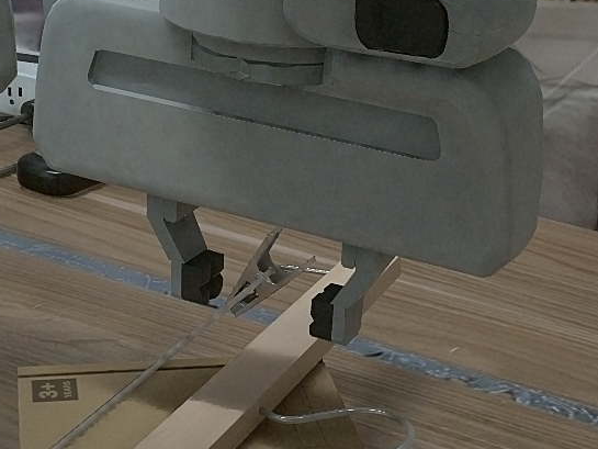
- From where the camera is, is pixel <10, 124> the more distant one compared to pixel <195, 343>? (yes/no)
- Yes
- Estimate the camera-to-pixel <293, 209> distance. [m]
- Pixel <293, 209> is at a depth of 0.460 m.
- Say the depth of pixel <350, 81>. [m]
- The depth of pixel <350, 81> is 0.422 m.
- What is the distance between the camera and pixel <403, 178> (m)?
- The distance from the camera to pixel <403, 178> is 0.437 m.
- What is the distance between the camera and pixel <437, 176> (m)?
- In camera coordinates, pixel <437, 176> has a depth of 0.431 m.
